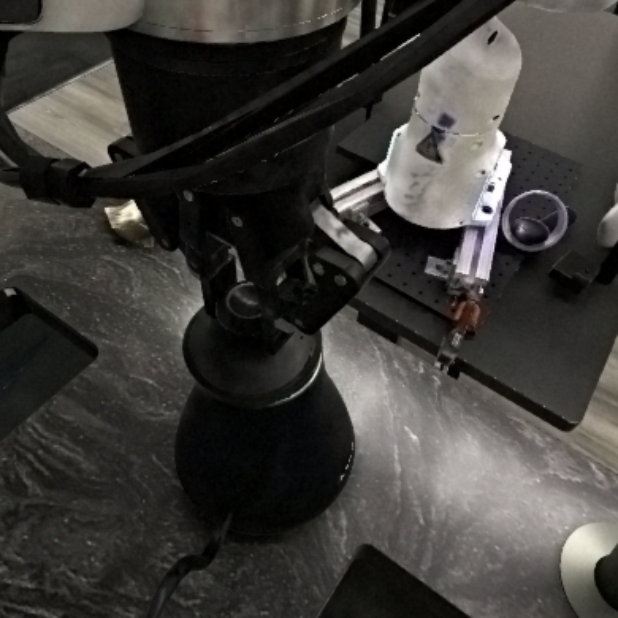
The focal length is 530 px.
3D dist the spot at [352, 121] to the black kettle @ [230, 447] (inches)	31.2
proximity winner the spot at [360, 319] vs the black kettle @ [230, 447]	black kettle @ [230, 447]
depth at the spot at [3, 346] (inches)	30.1
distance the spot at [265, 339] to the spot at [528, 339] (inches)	20.9
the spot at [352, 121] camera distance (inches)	39.1
